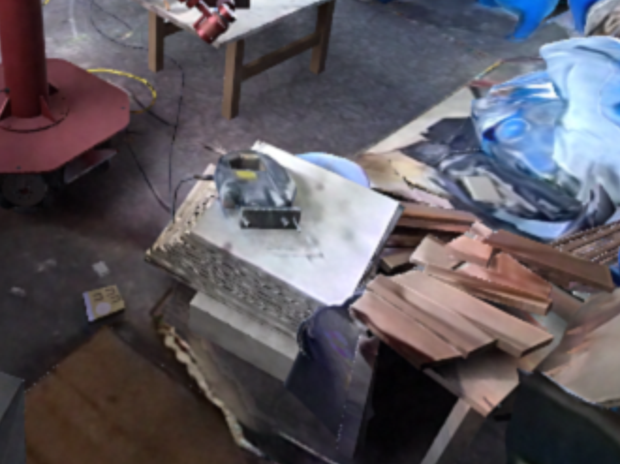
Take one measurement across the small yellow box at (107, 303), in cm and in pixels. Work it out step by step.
True size ≈ 10.1 cm
Endpoints: (84, 309), (122, 300)
Size in pixels = sqrt((122 - 84)^2 + (309 - 300)^2) = 39 px
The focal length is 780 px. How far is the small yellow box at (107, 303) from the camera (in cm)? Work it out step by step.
Distance from the camera = focal length * true size / size in pixels = 780 * 10.1 / 39 = 202.0 cm
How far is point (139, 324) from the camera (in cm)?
208.4
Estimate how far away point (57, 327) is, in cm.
205.5
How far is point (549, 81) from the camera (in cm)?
293.9
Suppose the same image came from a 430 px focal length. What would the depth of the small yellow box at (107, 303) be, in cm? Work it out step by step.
Distance from the camera = focal length * true size / size in pixels = 430 * 10.1 / 39 = 111.4 cm
